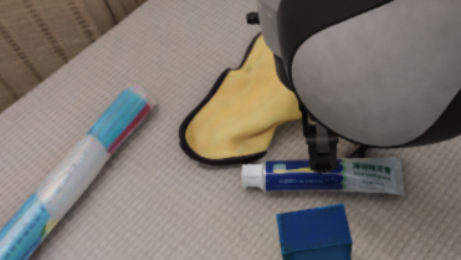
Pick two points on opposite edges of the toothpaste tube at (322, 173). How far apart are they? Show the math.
True size ~ 19.5 cm
Opposite edges: (242, 171), (402, 176)
Size in the image = sqrt((402 - 242)**2 + (176 - 171)**2) = 160 px
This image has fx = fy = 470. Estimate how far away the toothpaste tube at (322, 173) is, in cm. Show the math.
Depth = focal length * true size / size in the image = 470 * 19.5 / 160 = 57.3 cm
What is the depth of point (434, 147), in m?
0.596
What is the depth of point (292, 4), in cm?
19.5
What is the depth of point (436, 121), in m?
0.188
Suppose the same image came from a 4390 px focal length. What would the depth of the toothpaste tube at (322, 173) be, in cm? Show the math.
Depth = focal length * true size / size in the image = 4390 * 19.5 / 160 = 535.0 cm
